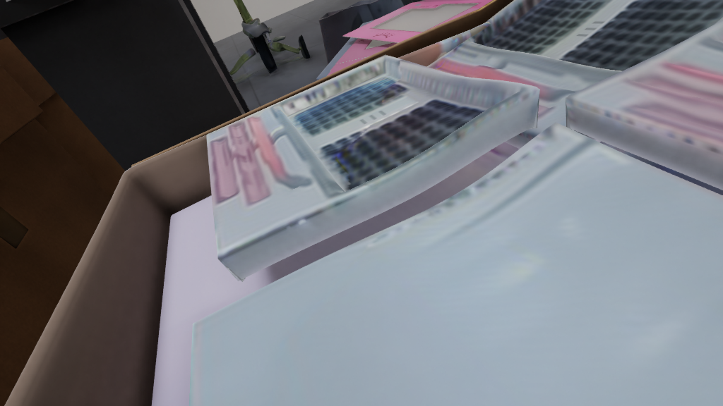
Operator: does the camera sit more than 20 cm from the spot at (191, 29)
(Y/N)
Robot: Y
Operator: Distance between the lash tray @ (289, 151) and the spot at (191, 29) please
No need to be exact.
Robot: Approx. 25 cm
Operator: Calculate the distance from the spot at (47, 392) to the spot at (186, 254). No need to be exact.
Robot: Approx. 11 cm
Operator: Does the lash tray @ (289, 151) fall at a range of less than 36 cm from the camera? (Y/N)
Robot: Y
Operator: Let me know how far beyond the spot at (66, 390) the spot at (580, 32) sits along the viewing direction. No need to be exact.
Robot: Approx. 12 cm
Operator: How far are the spot at (66, 390) and the spot at (170, 11) from each other? No need to be exact.
Robot: Approx. 34 cm
Operator: Estimate depth: the spot at (47, 392). No need to be exact.
Robot: Approx. 11 cm
Operator: Estimate the distance from the camera to the spot at (186, 254). No need to be exact.
Robot: Approx. 22 cm
